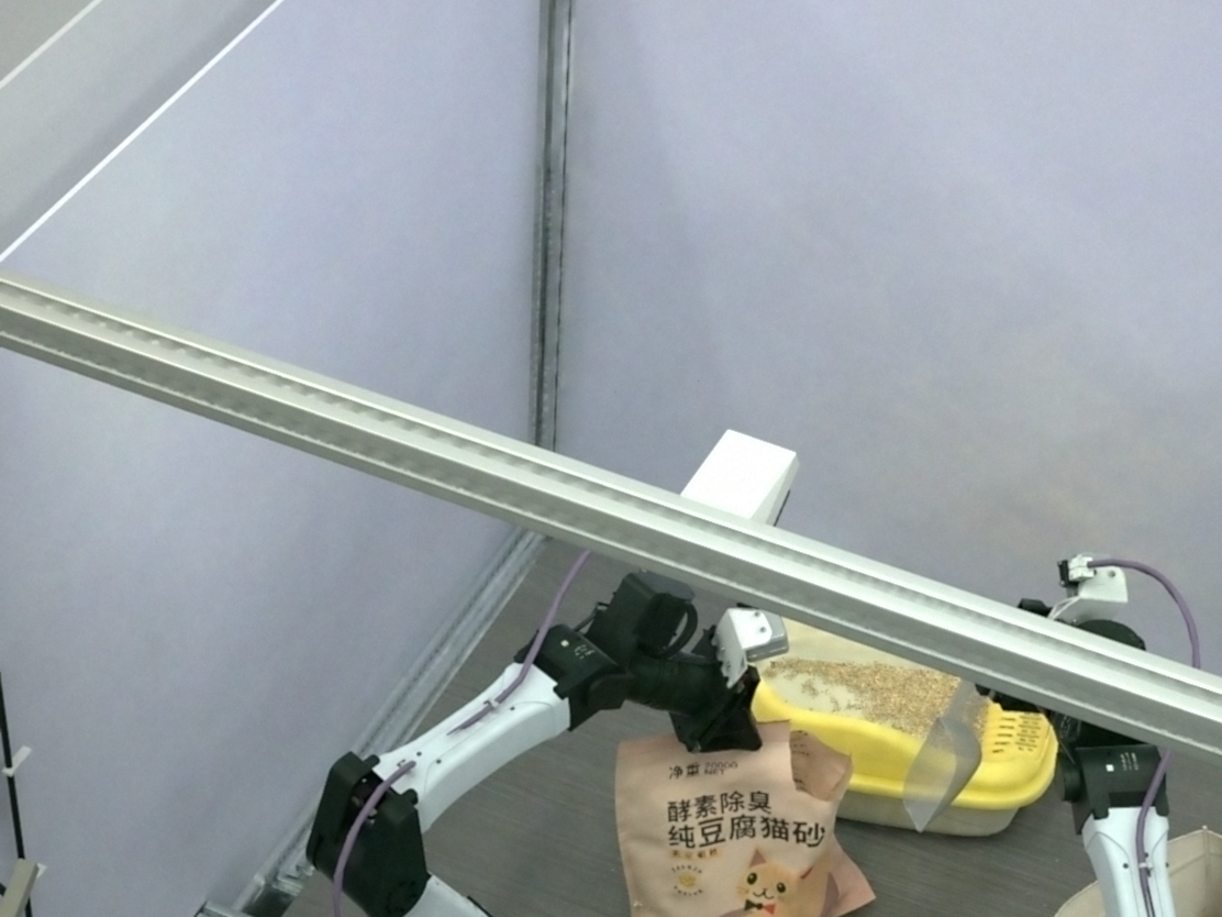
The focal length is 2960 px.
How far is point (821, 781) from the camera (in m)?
2.922
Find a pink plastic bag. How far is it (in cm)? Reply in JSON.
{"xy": [732, 840], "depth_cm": 286.2}
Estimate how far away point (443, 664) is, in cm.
326.3
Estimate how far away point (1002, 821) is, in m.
3.078
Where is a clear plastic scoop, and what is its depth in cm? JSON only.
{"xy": [924, 792], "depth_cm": 278.4}
